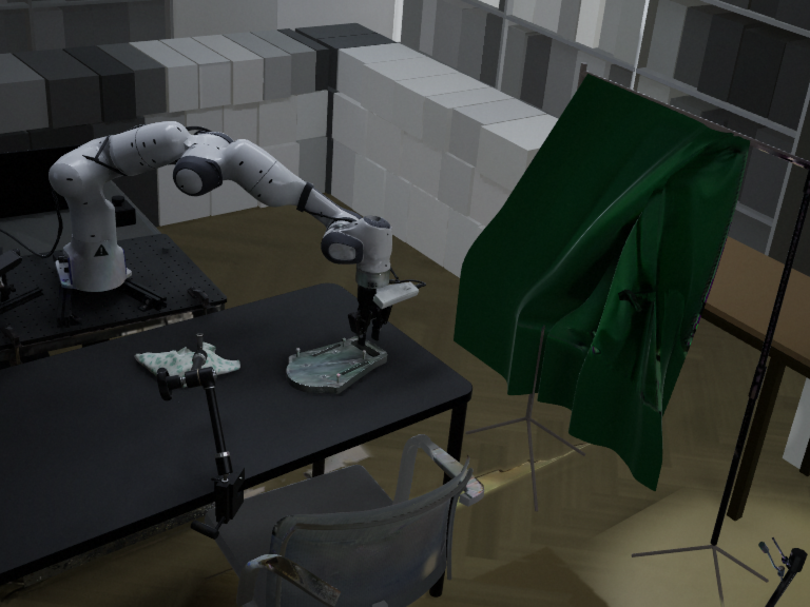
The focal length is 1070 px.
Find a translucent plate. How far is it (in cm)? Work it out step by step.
Pixel: (320, 367)
Endpoints: (285, 377), (386, 356)
Span in the image = sqrt((386 - 285)**2 + (377 - 356)**2) = 103 px
Actual span ~ 28.0 cm
Distance from the camera = focal length * actual span / span in the image = 1070 * 28.0 / 103 = 290.9 cm
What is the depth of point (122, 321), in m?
2.861
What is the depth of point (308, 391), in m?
2.711
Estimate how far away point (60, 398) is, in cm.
255.6
